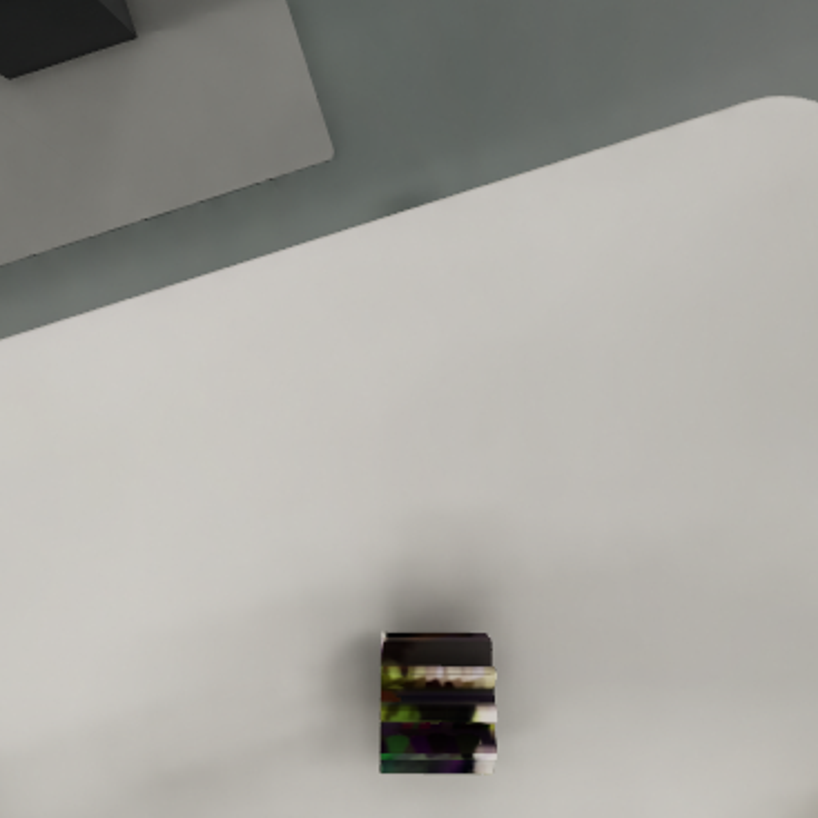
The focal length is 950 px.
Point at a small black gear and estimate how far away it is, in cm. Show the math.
Position in the image: (437, 669)
Endpoints: (437, 633), (437, 772)
Apparent size = 772 - 633 = 139 px
Real size ≈ 2.9 cm
Depth = focal length · real size / apparent size = 950 · 2.9 / 139 = 19.8 cm
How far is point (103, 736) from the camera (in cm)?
23.0
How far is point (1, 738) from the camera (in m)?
0.230
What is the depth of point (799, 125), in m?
0.222
